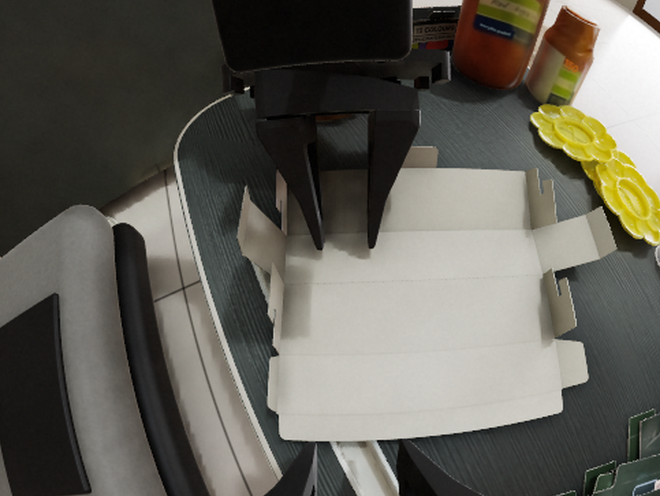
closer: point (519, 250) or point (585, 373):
point (585, 373)
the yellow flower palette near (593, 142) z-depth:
8 inches
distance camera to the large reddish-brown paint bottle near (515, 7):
7 inches
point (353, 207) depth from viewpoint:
8 inches
